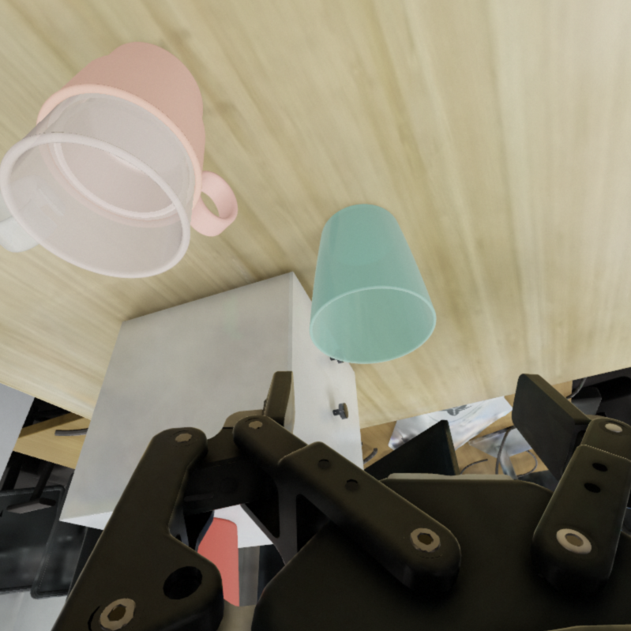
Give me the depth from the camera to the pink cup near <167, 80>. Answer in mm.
178
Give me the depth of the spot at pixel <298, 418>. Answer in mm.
245
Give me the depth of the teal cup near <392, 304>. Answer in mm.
280
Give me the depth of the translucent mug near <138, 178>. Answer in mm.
207
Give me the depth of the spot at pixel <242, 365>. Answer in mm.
274
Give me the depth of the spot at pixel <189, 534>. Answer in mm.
100
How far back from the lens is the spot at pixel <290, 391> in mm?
134
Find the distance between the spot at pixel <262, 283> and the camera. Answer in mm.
318
